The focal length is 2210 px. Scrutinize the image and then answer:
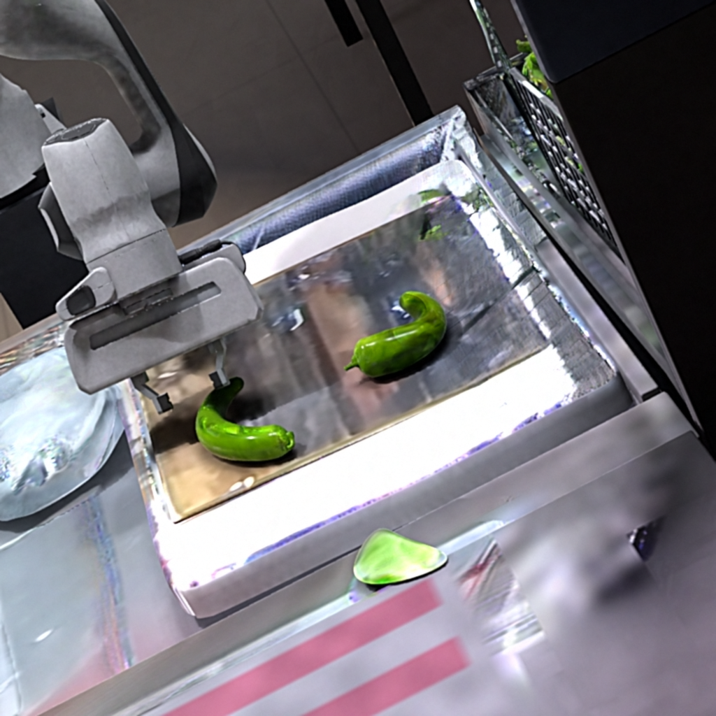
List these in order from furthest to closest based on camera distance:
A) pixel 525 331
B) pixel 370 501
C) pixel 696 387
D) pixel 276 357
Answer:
pixel 276 357, pixel 525 331, pixel 370 501, pixel 696 387

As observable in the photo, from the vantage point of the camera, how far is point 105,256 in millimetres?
2179

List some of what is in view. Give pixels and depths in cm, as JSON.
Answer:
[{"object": "curved green pepper", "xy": [422, 338], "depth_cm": 218.9}, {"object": "smooth green pepper", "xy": [211, 428], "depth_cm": 218.5}]

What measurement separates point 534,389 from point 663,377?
0.13m

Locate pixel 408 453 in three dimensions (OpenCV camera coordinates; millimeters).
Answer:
(48, 90, 2079)

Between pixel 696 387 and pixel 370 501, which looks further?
pixel 370 501

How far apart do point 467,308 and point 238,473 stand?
296 mm

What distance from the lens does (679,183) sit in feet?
5.96

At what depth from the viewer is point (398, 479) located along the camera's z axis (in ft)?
6.71

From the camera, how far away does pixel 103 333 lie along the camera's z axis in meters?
2.21

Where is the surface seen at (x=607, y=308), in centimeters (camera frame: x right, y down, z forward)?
(25.3, -5.1, 223.9)

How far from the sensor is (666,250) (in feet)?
6.04

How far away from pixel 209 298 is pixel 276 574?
310 mm

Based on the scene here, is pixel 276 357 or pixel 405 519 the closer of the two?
pixel 405 519

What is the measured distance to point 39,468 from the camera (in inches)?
91.87

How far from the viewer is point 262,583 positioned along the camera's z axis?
6.723 ft

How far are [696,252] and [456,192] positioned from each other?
0.65 meters

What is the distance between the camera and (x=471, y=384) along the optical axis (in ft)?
7.01
